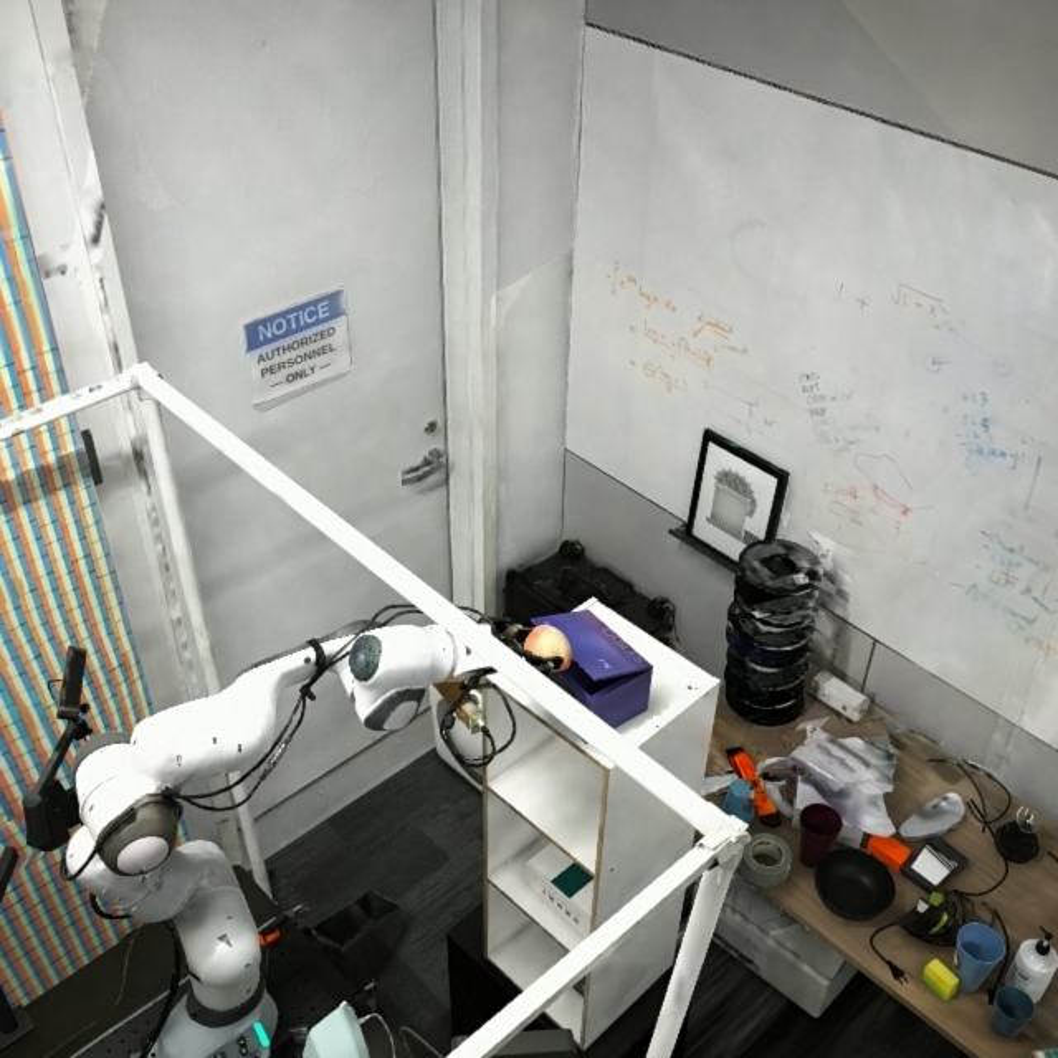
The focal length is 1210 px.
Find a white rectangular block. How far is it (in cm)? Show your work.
Location: (837, 691)
Opposite edges: (813, 678), (866, 713)
Span in pixels = sqrt((866 - 813)^2 + (713 - 678)^2) = 64 px
Actual span: about 15.2 cm
Distance from the camera = focal length * actual span / span in pixels = 1210 * 15.2 / 64 = 287.4 cm
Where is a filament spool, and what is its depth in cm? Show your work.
Location: (759, 695)
Opposite edges: (725, 681), (798, 697)
Span in pixels = sqrt((798 - 725)^2 + (697 - 681)^2) = 75 px
Actual span: about 17.9 cm
Distance from the camera = focal length * actual span / span in pixels = 1210 * 17.9 / 75 = 288.8 cm
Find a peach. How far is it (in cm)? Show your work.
Location: (539, 640)
Opposite edges: (530, 631), (570, 660)
Span in pixels = sqrt((570 - 530)^2 + (660 - 631)^2) = 49 px
Actual span: about 7.8 cm
Distance from the camera = focal length * actual span / span in pixels = 1210 * 7.8 / 49 = 192.6 cm
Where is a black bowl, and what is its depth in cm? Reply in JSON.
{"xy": [873, 886], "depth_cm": 261.6}
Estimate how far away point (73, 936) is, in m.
2.949
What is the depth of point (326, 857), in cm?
351.6
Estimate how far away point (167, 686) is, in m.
2.917
